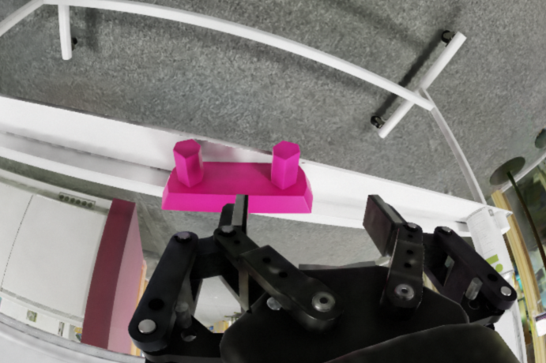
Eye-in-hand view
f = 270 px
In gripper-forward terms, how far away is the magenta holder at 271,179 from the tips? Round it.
9 centimeters.

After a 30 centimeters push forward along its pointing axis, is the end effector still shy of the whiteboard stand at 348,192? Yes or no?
No.

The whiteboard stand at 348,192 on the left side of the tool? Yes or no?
No.

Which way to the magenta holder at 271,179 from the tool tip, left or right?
Left.

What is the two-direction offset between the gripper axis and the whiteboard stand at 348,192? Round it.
9 centimeters to the right, then 6 centimeters down.

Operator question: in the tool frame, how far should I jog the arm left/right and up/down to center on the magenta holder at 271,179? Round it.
2 centimeters to the left, then 2 centimeters down.

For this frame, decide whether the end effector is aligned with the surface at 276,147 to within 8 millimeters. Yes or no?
No.

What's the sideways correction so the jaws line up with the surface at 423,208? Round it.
24 centimeters to the right.

